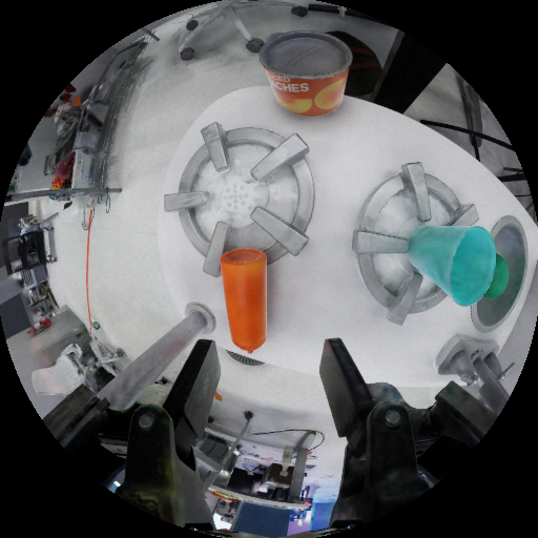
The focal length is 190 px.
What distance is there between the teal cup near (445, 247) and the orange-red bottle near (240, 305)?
Straight line: 5.7 inches.
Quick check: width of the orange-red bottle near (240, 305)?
Approximately 1.3 inches.
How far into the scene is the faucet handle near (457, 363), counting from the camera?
Maybe 4.9 inches.
